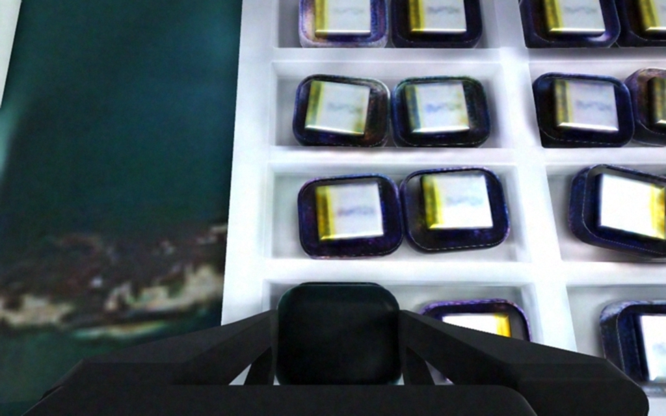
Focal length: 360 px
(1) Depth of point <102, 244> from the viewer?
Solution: Approx. 18.2 centimeters
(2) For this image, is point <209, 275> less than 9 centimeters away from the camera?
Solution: No
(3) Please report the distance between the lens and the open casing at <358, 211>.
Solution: Approx. 16.1 centimeters
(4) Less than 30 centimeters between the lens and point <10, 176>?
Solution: Yes
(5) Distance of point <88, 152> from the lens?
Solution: Approx. 19.5 centimeters
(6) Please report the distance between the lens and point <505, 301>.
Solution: Approx. 15.3 centimeters
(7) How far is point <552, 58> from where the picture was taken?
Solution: Approx. 18.3 centimeters
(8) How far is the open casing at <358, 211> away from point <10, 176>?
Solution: Approx. 18.5 centimeters
